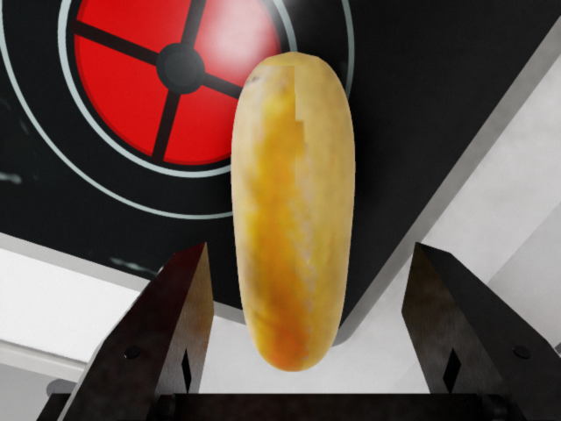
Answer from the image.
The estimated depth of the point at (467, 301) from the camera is 7.7 cm.
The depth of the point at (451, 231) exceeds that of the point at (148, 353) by 7.6 cm.
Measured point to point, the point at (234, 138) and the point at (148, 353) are 5.7 cm apart.
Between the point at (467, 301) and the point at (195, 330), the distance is 6.0 cm.
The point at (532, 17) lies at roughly 10.4 cm from the camera.
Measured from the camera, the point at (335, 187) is 9.6 cm away.
